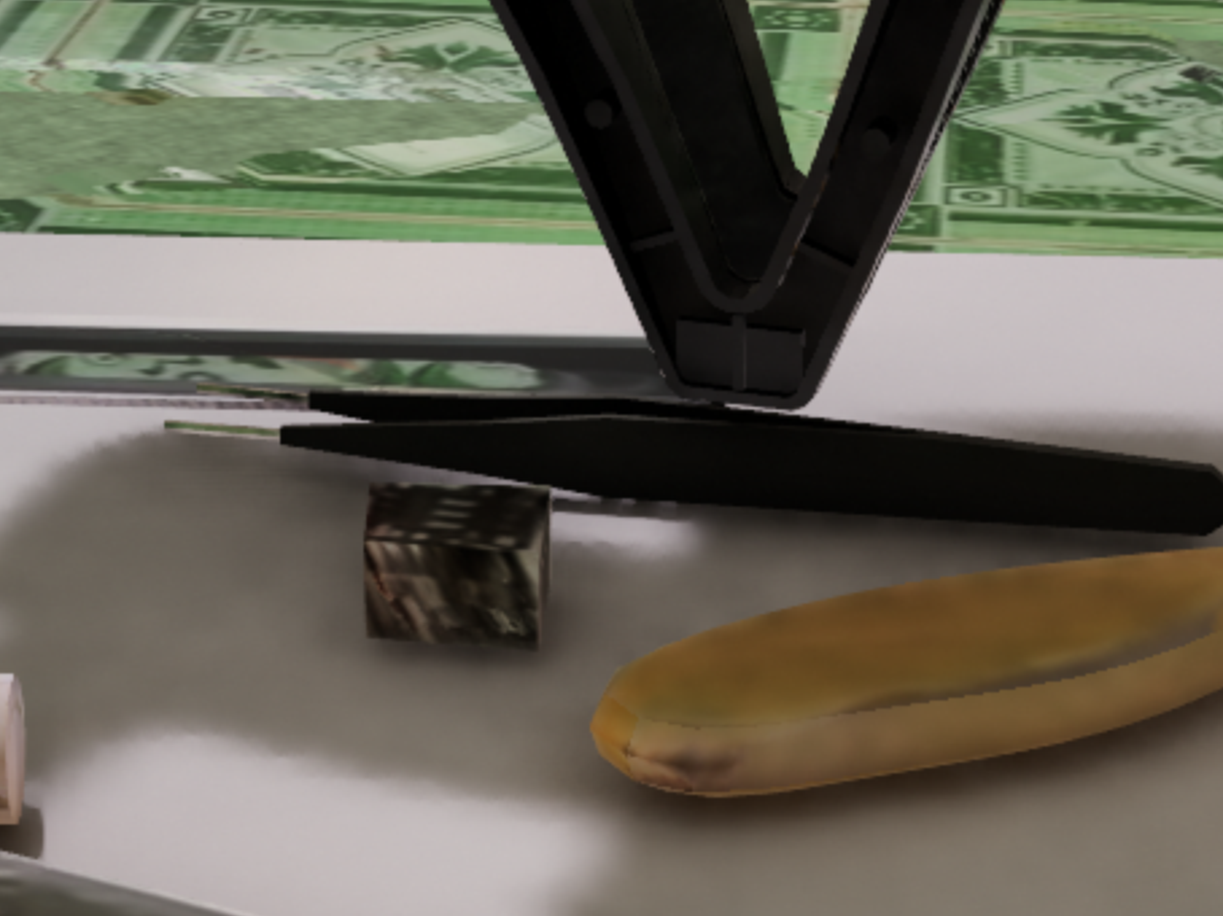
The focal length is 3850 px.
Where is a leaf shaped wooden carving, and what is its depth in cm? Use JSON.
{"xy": [685, 699], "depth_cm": 32.2}
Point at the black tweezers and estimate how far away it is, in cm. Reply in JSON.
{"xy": [715, 443], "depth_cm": 38.2}
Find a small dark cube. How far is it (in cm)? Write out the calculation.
Position in the image: (467, 569)
Edge pixels: (364, 564), (549, 568)
Size in pixels = √((549 - 364)² + (568 - 564)²) = 185 px
Real size ≈ 1.7 cm
Depth = focal length · real size / size in pixels = 3850 · 1.7 / 185 = 35.4 cm
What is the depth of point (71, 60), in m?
1.421
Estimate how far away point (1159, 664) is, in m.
0.337
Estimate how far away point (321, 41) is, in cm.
145.4
